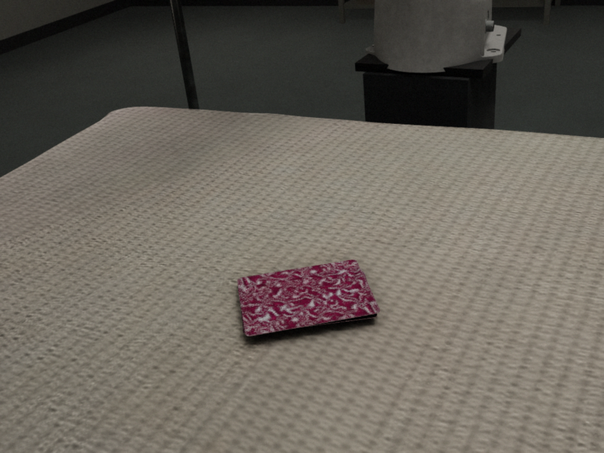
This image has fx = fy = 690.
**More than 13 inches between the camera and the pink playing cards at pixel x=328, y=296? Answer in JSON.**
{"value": true}

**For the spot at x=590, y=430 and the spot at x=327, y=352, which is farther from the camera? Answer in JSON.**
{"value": "spot at x=327, y=352"}

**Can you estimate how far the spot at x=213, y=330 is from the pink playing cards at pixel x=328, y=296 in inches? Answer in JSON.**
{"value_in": 3.1}

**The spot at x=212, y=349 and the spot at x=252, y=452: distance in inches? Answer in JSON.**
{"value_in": 3.6}

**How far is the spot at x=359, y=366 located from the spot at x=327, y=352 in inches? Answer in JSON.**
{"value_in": 0.9}

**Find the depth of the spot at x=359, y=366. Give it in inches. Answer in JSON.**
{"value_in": 16.1}

